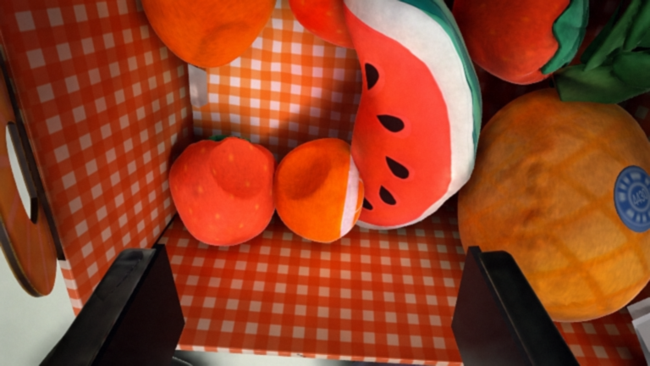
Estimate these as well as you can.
Question: How far are you from the strawberry at pixel <224, 203>? Measure from the fingertips. Roughly is fine.
Answer: Approx. 4 in

Question: Q: lateral offset of the spot at pixel <211, 252> from the end effector's fingertips. Roughly is fine.
Answer: Left by 2 in

Question: Relative to my gripper, is the spot at pixel <642, 124> on the left or the right?
Answer: Right

Question: Which is closer to the hand's fingertips, the spot at pixel <21, 243> or the orange plush fruit at pixel <308, 182>?
Answer: The spot at pixel <21, 243>

Question: Looking at the gripper, is the watermelon slice plush at pixel <437, 101> off to its left or its right?
Answer: Right

